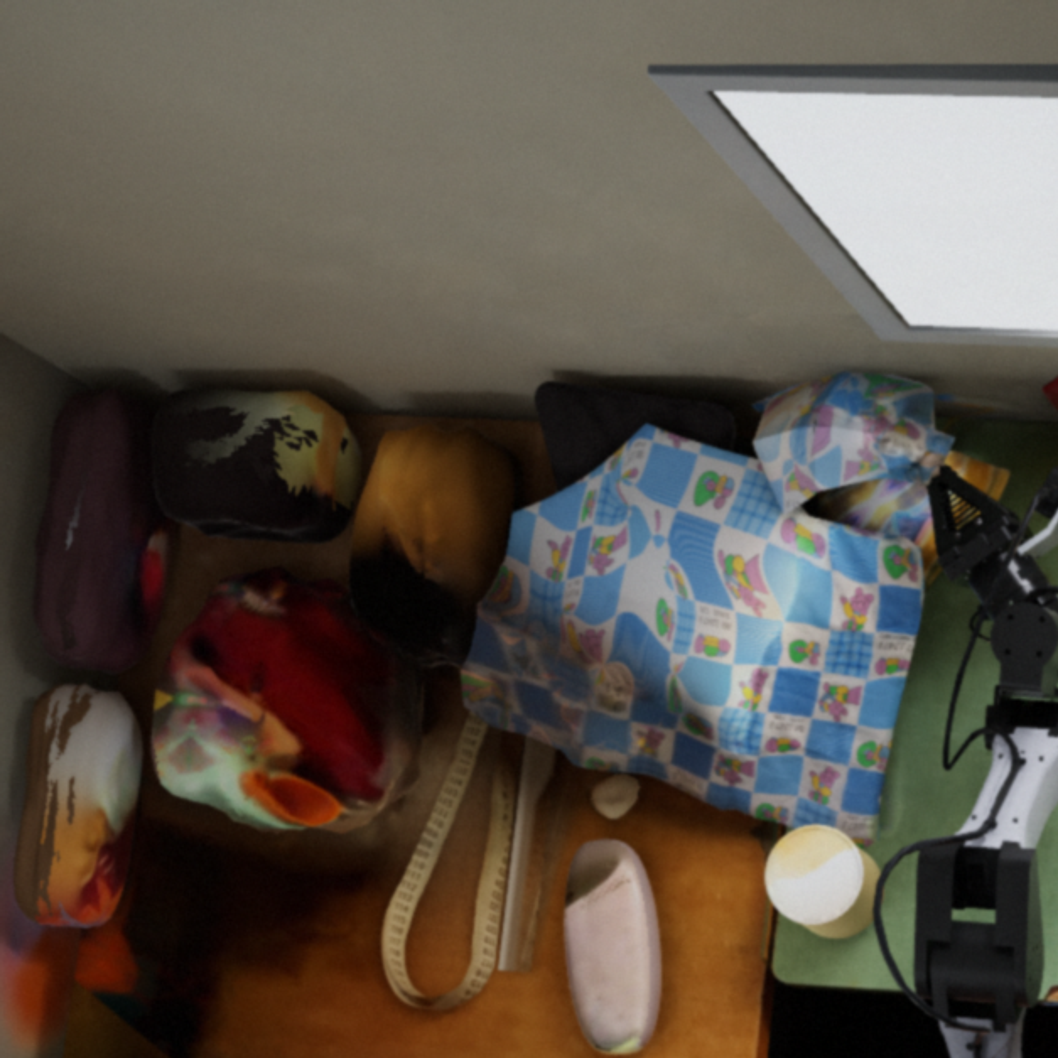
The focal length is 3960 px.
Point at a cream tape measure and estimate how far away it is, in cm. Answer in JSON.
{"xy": [491, 913], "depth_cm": 351.2}
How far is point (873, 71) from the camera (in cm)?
258.7
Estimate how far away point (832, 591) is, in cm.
335.7
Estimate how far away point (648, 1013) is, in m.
3.422
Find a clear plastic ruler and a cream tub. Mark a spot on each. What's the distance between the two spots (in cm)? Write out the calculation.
Clear plastic ruler: at (520, 869), depth ~ 351.8 cm
Cream tub: at (812, 883), depth ~ 333.2 cm
Difference across the image ~ 26.2 cm
Depth difference = 351.8 - 333.2 = 18.6 cm
Distance = sqrt(difference across the image**2 + depth difference**2) = sqrt(26.2**2 + 18.6**2) = 32.1 cm
